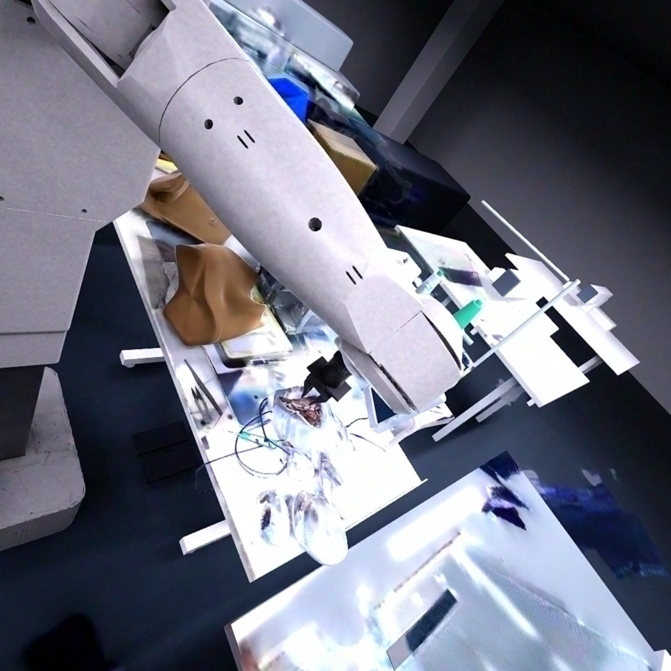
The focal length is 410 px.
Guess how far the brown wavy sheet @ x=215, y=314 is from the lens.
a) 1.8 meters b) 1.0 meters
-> b)
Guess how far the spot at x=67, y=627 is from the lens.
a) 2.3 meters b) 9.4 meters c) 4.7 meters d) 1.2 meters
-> d)
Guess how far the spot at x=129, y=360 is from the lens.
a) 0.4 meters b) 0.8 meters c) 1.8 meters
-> c)
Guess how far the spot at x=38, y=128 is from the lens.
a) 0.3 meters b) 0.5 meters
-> b)
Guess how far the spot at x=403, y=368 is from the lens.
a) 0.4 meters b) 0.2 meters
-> a)
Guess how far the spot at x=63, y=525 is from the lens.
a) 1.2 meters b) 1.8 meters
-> a)
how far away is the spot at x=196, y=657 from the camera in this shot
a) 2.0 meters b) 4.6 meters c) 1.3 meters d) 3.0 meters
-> c)
